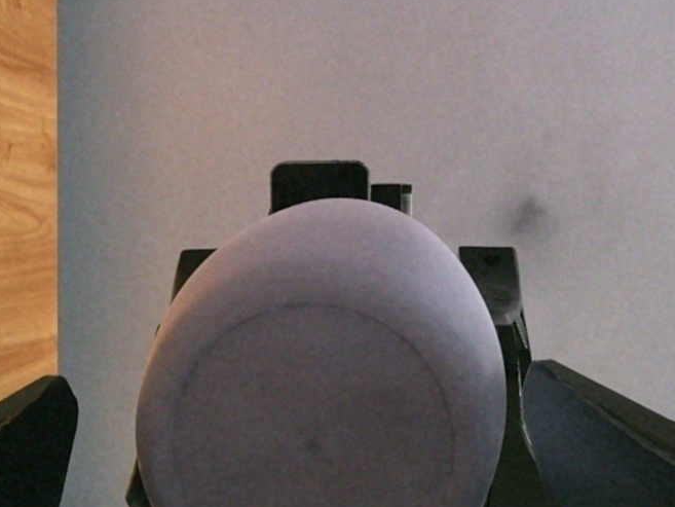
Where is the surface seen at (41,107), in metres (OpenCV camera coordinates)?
(-0.270, -0.133, 0.699)

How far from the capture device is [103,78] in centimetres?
79.7

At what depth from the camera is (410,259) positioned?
0.416 ft

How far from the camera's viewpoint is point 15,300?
648mm

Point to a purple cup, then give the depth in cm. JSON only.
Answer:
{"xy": [309, 382], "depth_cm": 11.2}

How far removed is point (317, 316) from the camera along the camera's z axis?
0.366 ft

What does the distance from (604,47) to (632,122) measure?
7.9 cm

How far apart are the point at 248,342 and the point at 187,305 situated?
12mm

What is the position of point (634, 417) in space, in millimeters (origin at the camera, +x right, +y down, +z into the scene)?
(41, 23, 109)

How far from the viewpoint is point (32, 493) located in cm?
12.5

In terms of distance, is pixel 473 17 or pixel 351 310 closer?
pixel 351 310

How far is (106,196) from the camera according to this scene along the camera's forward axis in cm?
80.3

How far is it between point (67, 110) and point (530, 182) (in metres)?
0.482

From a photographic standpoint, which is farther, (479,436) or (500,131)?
(500,131)

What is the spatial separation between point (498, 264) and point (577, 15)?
1.921 feet

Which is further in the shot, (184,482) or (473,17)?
(473,17)

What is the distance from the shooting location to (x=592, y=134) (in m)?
0.785

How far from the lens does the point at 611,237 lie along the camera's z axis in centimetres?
78.8
